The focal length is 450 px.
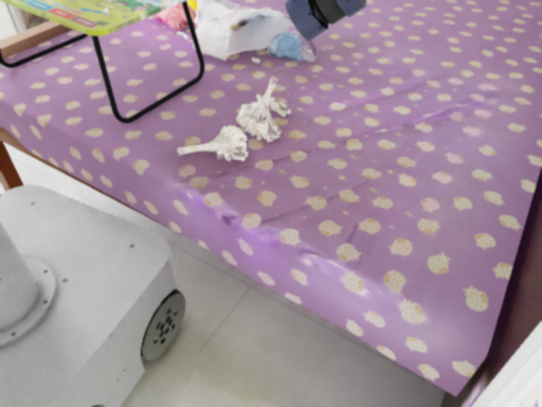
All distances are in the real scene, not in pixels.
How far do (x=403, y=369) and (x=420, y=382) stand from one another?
52 mm

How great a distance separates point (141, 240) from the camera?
3.708ft

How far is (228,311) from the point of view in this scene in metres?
1.34

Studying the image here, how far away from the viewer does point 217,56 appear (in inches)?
56.58

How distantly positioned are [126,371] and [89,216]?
0.41 metres

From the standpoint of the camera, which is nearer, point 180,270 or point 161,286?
point 161,286

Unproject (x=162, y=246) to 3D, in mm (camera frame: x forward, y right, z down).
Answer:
(1117, -270, 107)

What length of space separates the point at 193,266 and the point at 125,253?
1.269 feet

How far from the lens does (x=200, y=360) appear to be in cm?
122.9

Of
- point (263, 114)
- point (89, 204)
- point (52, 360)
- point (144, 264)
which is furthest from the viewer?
point (89, 204)

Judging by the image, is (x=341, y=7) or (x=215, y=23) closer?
(x=341, y=7)

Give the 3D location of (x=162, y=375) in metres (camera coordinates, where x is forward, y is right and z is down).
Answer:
(1.197, -0.289, 0.459)

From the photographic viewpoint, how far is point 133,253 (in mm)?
1098

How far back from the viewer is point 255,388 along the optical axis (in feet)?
3.87

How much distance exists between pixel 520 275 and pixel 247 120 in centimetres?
70.8

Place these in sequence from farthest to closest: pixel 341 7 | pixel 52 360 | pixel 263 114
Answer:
pixel 263 114, pixel 52 360, pixel 341 7

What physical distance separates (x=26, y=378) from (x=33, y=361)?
3.5 cm

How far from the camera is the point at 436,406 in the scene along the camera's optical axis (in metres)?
1.16

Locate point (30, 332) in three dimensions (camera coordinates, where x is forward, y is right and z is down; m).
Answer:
(0.941, -0.505, 0.270)

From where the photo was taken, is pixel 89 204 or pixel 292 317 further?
pixel 89 204

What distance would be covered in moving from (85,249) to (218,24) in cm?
82.2

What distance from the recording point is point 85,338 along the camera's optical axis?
93.4 cm

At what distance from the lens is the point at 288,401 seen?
3.793 ft
